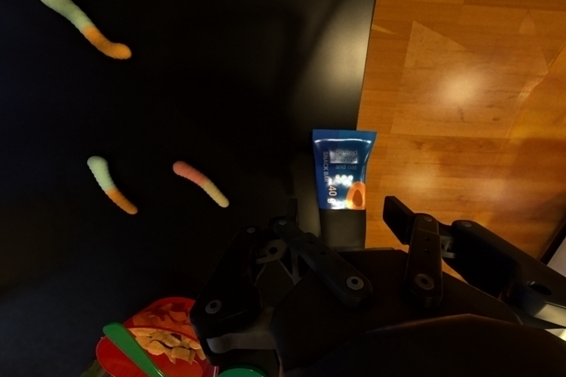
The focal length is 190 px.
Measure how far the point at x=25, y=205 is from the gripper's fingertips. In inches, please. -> approximately 12 in
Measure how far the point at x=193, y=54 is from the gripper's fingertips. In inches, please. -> approximately 6 in
